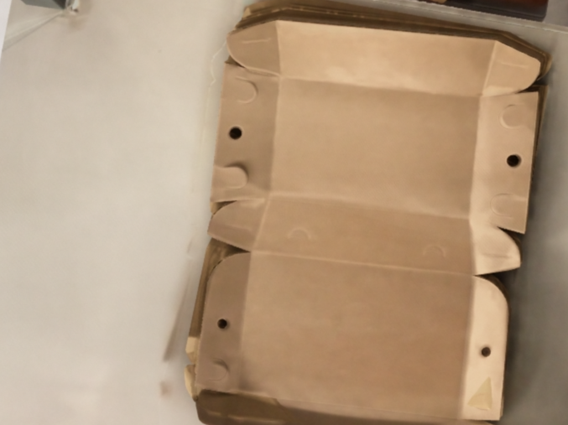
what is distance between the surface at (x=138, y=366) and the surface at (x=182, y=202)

around 15.1 cm

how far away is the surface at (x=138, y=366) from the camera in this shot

around 115.1 cm

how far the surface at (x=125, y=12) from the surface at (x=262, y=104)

around 15.7 cm

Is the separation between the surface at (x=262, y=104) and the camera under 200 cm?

yes

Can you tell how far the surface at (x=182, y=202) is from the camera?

around 116.2 cm

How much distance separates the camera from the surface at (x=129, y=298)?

around 115.8 cm

